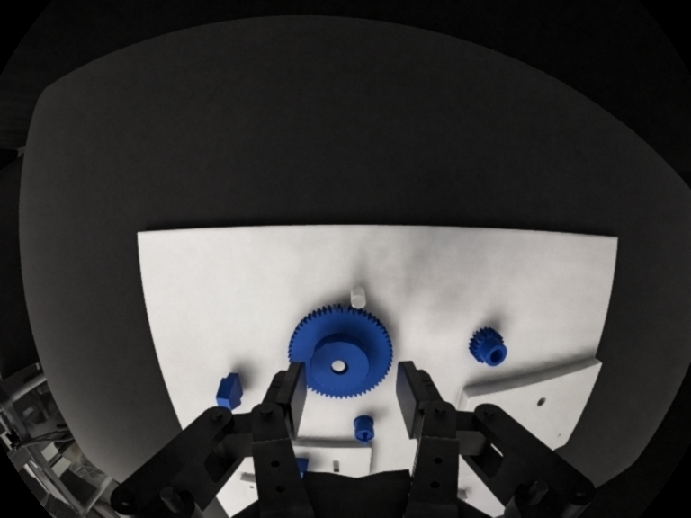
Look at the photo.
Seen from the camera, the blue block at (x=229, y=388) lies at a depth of six inches.
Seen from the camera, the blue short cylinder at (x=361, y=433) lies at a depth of six inches.
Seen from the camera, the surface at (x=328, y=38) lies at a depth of five inches.
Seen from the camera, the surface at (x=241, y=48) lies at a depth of five inches.
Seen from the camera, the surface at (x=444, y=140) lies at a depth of six inches.
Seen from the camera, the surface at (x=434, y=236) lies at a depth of six inches.
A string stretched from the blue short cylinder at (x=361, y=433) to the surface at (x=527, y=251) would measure seven inches.
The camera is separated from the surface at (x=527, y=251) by six inches.
